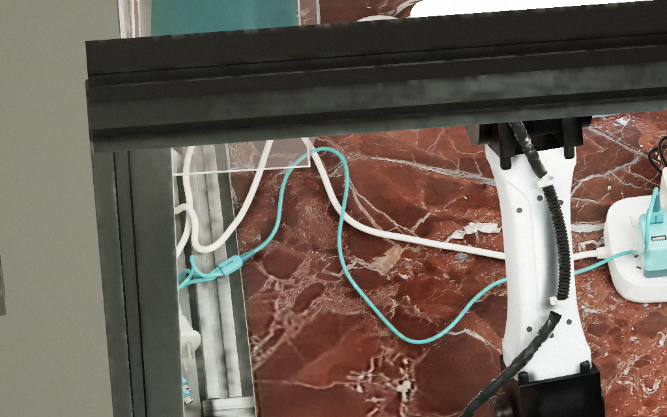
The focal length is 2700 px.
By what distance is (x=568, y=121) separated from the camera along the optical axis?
206.6cm

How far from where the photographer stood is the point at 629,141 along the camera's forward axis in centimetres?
249.5

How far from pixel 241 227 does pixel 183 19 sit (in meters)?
0.354

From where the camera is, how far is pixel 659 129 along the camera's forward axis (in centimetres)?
250.4

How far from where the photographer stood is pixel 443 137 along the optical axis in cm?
249.4

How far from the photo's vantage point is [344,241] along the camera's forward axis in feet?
7.946

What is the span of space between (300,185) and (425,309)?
17.4 cm

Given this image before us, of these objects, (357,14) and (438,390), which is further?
(357,14)

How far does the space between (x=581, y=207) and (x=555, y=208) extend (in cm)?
37.3

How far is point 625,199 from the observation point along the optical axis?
7.929 feet

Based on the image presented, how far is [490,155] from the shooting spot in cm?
209.6

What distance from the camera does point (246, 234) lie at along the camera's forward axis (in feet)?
7.950

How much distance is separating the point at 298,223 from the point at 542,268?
1.244ft

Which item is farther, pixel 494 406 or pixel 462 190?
pixel 462 190

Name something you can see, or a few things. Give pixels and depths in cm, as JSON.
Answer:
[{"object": "white power strip cord", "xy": [380, 233], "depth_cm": 242.1}, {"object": "teal cable", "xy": [391, 327], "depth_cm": 236.5}]

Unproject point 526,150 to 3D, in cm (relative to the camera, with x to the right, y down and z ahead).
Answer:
(14.8, -4.4, 206.2)

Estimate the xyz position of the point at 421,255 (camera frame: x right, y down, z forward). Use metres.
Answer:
(0.079, 0.042, 2.415)

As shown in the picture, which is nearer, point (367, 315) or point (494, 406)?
point (494, 406)
